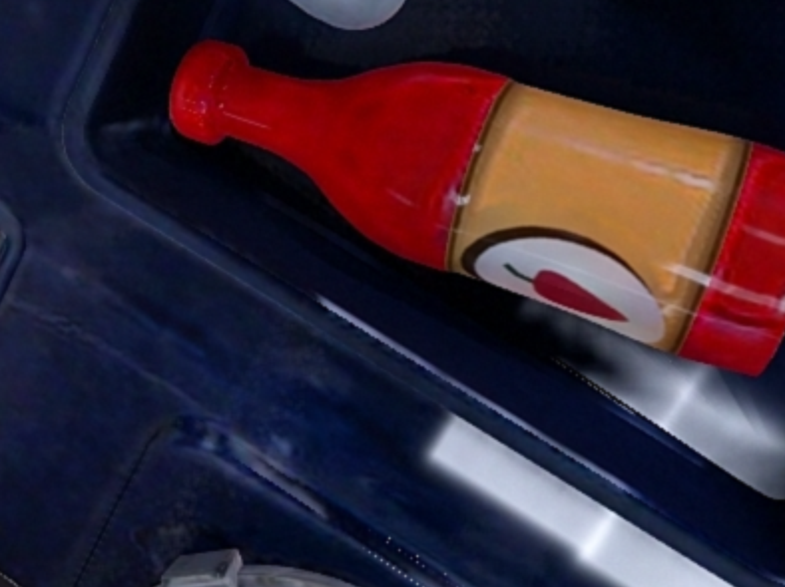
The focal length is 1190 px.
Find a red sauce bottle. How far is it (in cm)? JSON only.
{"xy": [692, 235], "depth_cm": 16.1}
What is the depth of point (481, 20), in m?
0.197
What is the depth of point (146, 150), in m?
0.210
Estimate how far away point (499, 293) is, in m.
0.204
